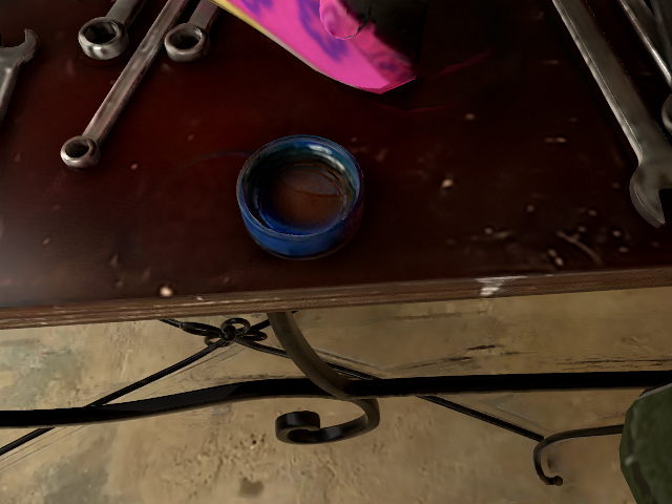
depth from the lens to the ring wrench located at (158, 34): 24.8 cm
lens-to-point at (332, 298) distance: 20.3 cm
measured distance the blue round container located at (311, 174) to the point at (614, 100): 12.1 cm
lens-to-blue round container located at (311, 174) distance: 21.3 cm
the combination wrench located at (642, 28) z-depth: 24.7 cm
